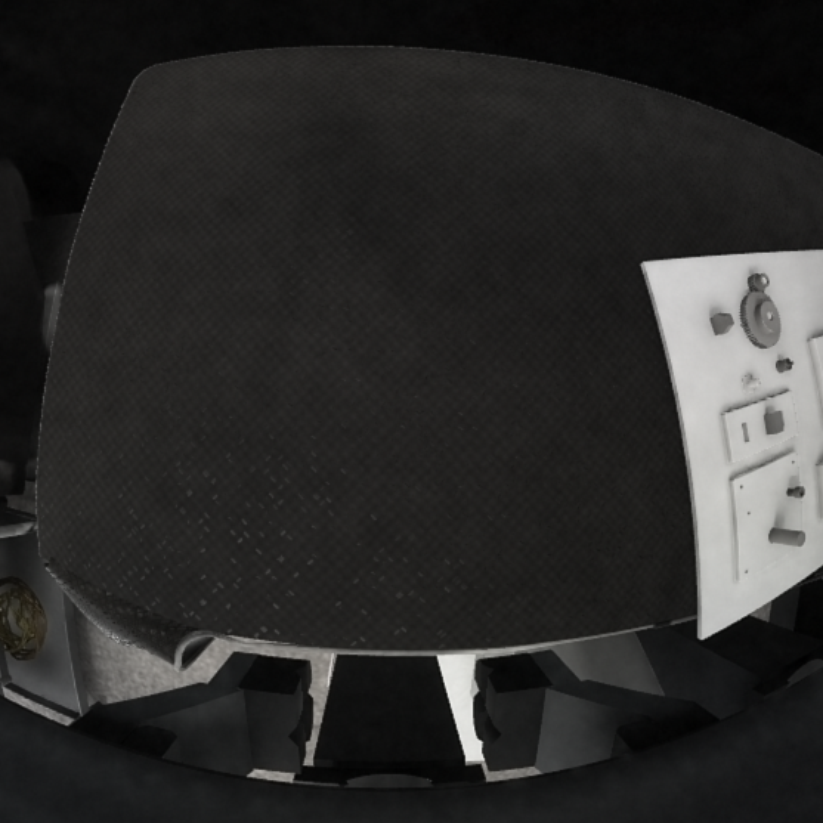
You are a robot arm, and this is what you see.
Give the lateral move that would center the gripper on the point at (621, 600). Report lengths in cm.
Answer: Looks like 21 cm to the right.
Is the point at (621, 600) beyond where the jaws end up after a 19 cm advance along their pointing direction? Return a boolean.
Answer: true
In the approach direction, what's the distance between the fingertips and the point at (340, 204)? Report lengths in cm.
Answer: Still 28 cm.
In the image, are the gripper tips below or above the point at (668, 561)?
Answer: The gripper tips appear below the point at (668, 561) in the image.
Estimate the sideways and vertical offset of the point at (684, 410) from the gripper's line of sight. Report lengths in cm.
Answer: Slide 27 cm to the right and 7 cm up.
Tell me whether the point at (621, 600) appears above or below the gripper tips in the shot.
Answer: The point at (621, 600) appears above the gripper tips in the shot.
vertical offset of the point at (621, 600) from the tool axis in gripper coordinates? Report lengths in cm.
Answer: The TCP, moving up or down in gripper coordinates to center on the point at (621, 600), needs to go 10 cm down.
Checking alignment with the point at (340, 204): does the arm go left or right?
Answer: The point at (340, 204)? left.
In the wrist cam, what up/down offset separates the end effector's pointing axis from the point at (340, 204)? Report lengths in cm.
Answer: Just 27 cm up.
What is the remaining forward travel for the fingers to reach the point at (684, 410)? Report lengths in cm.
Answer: Estimated 27 cm.
